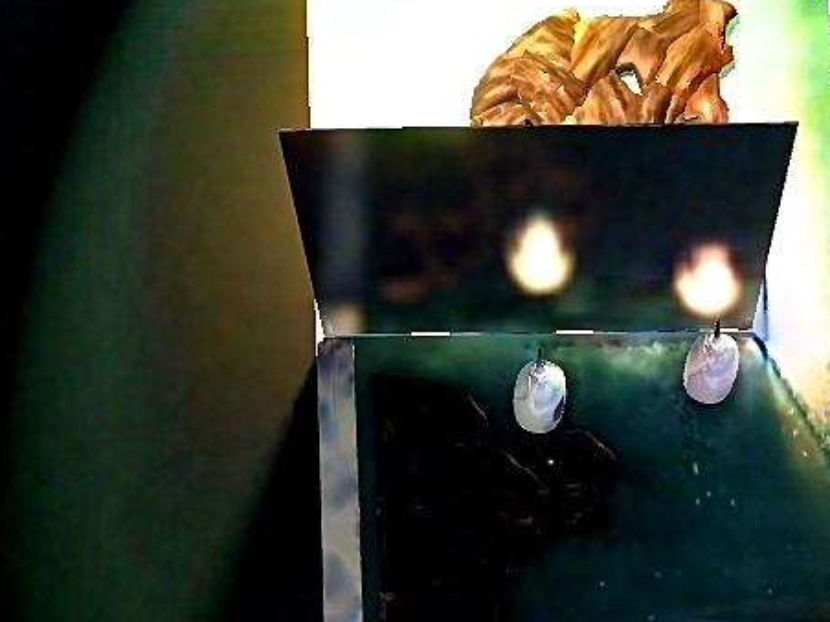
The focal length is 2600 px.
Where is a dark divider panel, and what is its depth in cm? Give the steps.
Pixel: (513, 199)
Edge pixels: (301, 232), (774, 226)
Size in the image = sqrt((774 - 301)^2 + (232 - 226)^2) = 473 px
Real size: about 33.4 cm
Distance from the camera = focal length * real size / size in the image = 2600 * 33.4 / 473 = 183.6 cm
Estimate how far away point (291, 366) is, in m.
2.033
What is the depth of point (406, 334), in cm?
203.9
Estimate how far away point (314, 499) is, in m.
1.983
